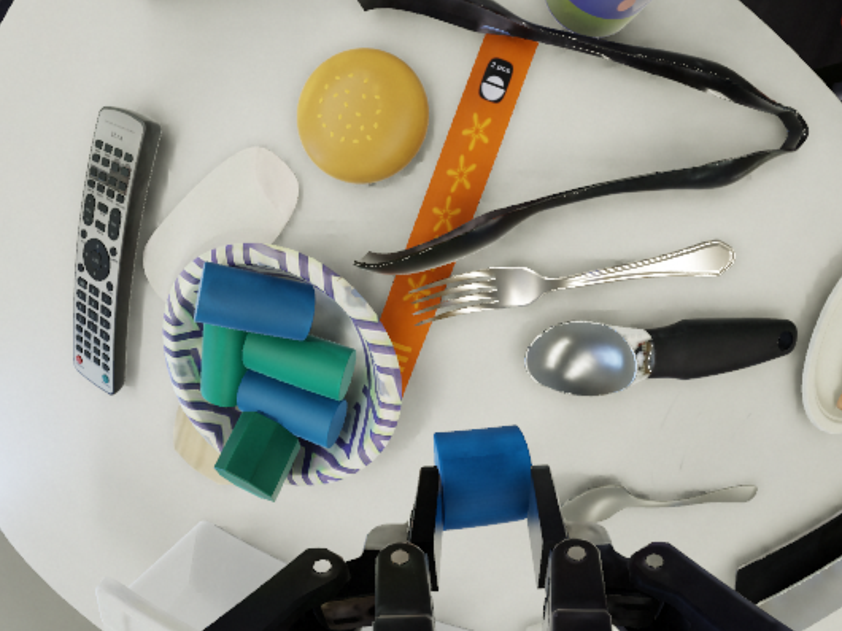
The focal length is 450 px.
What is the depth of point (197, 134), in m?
0.233
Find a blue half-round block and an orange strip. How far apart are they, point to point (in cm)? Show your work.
Blue half-round block: pixel (485, 476), depth ≈ 12.8 cm
Orange strip: pixel (475, 140), depth ≈ 22.8 cm
Difference across the image ≈ 12.8 cm
Depth difference = 22.8 − 12.8 = 10.0 cm
Distance = √(difference across the image² + depth difference²) = √(12.8² + 10.0²) = 16.2 cm
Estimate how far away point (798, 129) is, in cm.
21.5
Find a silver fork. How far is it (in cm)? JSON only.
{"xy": [688, 261], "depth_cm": 24.2}
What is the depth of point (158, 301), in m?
0.254
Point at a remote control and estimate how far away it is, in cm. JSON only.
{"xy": [107, 234], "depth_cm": 22.4}
